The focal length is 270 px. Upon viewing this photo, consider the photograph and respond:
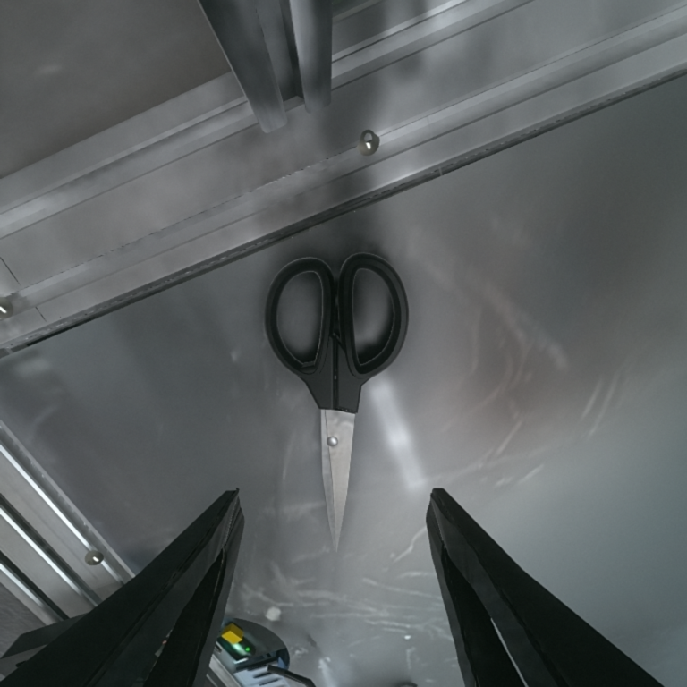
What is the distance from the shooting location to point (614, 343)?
5.79 inches

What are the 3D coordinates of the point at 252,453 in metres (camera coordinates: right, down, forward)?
(-0.052, 0.063, 0.157)

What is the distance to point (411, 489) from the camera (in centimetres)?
16.9

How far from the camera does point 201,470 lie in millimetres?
158

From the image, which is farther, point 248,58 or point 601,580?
point 601,580

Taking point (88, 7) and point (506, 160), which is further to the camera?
point (506, 160)

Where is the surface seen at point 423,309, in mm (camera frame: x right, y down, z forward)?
(41, -17, 137)

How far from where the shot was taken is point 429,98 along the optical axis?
0.110m

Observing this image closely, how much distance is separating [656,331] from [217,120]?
9.49 inches

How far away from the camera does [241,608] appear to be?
19.1cm

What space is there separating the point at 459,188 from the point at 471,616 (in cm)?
15.2

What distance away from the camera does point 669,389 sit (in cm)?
15.7

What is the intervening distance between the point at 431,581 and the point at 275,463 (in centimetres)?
14.5

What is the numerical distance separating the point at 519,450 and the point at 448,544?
0.390 feet

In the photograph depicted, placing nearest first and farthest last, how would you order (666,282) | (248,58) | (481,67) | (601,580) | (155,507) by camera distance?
(248,58) → (481,67) → (666,282) → (155,507) → (601,580)

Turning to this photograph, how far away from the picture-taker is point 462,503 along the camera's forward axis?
173 mm

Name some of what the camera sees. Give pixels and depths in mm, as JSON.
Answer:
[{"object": "black scissors", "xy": [338, 461], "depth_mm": 151}]

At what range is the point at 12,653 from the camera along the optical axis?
0.525 feet
